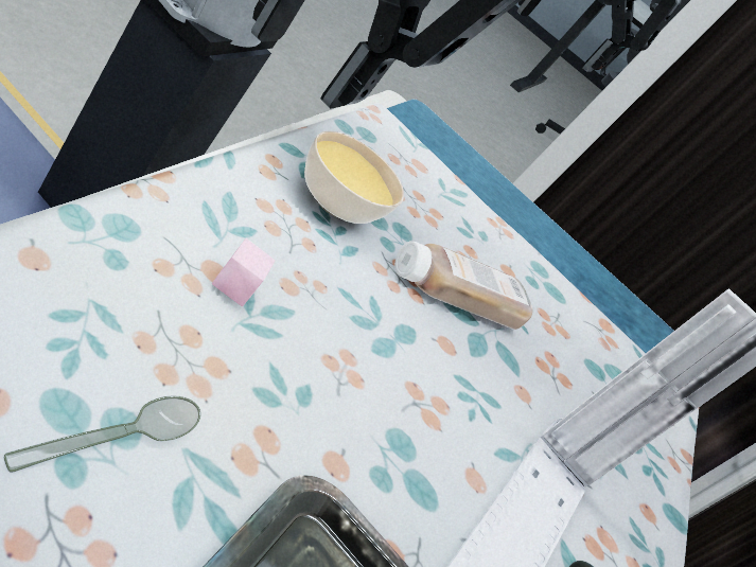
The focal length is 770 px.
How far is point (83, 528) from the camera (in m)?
0.442
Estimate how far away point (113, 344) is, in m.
0.552
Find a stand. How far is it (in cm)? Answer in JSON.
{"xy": [528, 524], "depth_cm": 64.2}
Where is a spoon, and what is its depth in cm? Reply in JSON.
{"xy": [163, 411], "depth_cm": 52.9}
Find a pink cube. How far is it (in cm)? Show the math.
Pixel: (247, 262)
Edges: (227, 295), (261, 250)
Span in the image = sqrt((261 - 227)**2 + (295 - 250)**2) = 56 px
Real span ~ 4.9 cm
Distance from the camera = focal length * real span / span in the image = 770 * 4.9 / 56 = 67.4 cm
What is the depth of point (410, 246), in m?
0.829
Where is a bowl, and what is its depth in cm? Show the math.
Pixel: (343, 164)
Edges: (312, 143), (385, 216)
Span in the image = sqrt((385 - 312)**2 + (216 - 143)**2) = 103 px
Real span ~ 11.0 cm
Distance from the camera = focal length * real span / span in the image = 770 * 11.0 / 103 = 82.2 cm
